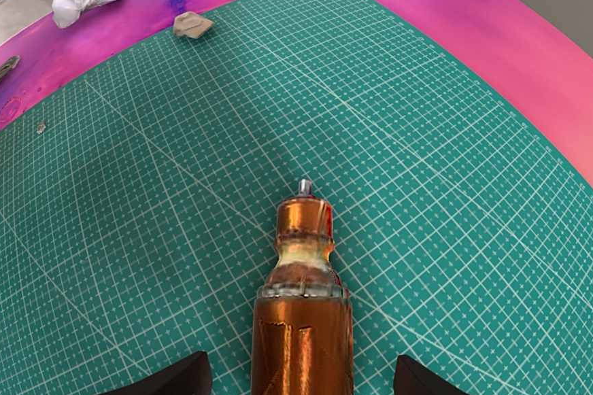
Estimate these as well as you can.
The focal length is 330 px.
Your fingertips get to the beige scrap located at (x=186, y=27) if you move the hand 8 centimetres left, 14 centimetres up and 13 centimetres forward.
Your fingertips get to point (x=0, y=261) if you move the hand 17 centimetres left, 1 centimetre up and 3 centimetres forward.
The lateral correction needed for point (x=137, y=352) is to the left.
